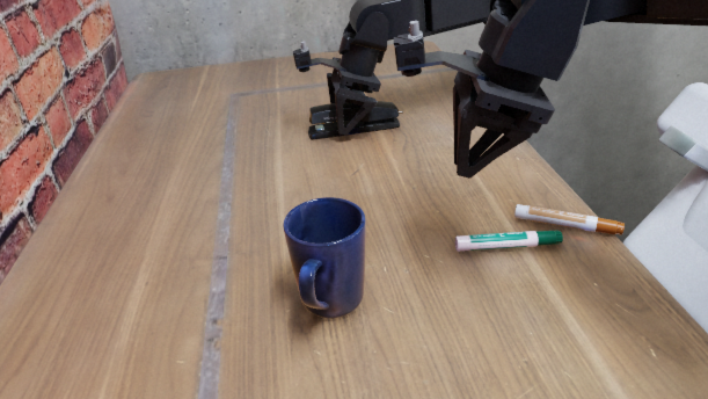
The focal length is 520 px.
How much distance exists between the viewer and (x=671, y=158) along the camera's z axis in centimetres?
161.4

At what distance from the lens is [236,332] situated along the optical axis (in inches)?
20.78

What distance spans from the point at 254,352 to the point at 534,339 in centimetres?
26.9

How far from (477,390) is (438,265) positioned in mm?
168

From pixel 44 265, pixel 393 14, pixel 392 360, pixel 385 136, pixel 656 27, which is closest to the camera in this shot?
pixel 392 360

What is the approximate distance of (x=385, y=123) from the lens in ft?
2.93

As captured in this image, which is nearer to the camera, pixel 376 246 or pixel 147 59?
pixel 376 246

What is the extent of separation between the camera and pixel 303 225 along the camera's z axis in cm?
54.0

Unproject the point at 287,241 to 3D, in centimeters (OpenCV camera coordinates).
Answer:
(-6.4, 4.1, 49.6)

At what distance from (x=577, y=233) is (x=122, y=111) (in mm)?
880

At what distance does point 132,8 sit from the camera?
3.860 ft

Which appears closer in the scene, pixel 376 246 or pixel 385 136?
pixel 376 246

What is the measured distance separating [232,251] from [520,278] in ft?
1.11

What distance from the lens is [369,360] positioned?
19.31 inches

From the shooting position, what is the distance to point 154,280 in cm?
60.3

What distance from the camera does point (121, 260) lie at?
0.64 m

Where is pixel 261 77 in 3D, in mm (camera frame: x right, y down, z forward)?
(-210, -277, 1167)

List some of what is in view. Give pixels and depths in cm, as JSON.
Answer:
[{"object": "dark blue cup", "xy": [308, 227], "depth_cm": 54.7}, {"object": "green marker", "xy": [500, 239], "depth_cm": 60.5}, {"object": "orange marker", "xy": [537, 215], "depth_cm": 64.5}]
